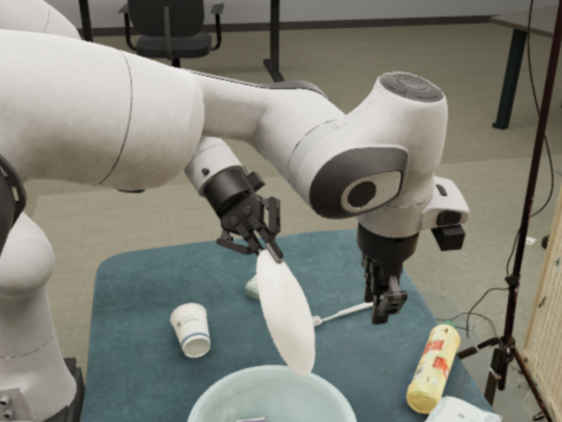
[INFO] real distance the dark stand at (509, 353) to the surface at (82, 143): 175.8 cm
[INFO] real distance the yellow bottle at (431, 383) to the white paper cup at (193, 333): 44.7 cm
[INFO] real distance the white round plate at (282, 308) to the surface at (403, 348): 40.9 cm
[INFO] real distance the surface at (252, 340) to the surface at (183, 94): 85.3 cm
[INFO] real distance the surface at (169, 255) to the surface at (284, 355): 67.1 cm
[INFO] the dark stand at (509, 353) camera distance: 193.3 cm
